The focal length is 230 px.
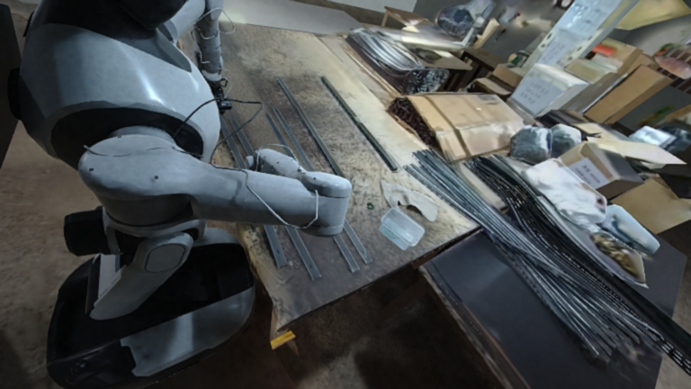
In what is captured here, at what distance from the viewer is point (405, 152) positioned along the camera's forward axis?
4.788 ft

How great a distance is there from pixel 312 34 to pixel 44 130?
2.621 m

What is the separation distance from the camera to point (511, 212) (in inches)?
53.45

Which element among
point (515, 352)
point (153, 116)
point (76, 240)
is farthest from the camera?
point (515, 352)

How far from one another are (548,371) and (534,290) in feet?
1.039

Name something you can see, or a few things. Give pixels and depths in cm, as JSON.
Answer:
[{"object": "dark grey leather strip", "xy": [273, 238], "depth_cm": 83.1}, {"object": "light grey cloth", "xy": [406, 194], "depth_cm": 116.9}]

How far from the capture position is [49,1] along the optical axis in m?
0.317

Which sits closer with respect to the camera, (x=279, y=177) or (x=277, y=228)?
(x=279, y=177)

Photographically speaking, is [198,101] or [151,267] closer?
[198,101]

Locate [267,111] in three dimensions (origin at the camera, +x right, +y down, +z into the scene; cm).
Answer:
(-45.5, -48.7, 136.3)

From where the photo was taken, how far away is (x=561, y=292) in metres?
1.015

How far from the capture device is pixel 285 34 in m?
2.239

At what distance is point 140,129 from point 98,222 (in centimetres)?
47.4

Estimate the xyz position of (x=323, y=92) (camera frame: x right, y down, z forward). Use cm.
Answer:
(-16.1, -74.4, 169.8)

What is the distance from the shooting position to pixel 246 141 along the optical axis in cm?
114.4

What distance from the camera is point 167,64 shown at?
0.415 m

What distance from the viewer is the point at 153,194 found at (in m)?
0.314

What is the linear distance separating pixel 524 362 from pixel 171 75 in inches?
50.80
